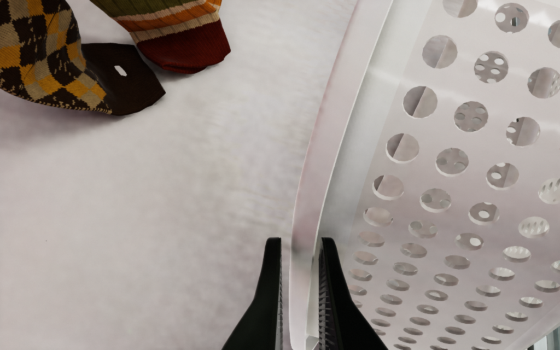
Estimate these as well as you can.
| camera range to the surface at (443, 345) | 19 cm. |
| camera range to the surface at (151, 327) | 29 cm. |
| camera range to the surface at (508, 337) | 17 cm. |
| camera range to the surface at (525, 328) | 16 cm. |
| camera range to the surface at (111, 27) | 40 cm. |
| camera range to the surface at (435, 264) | 15 cm. |
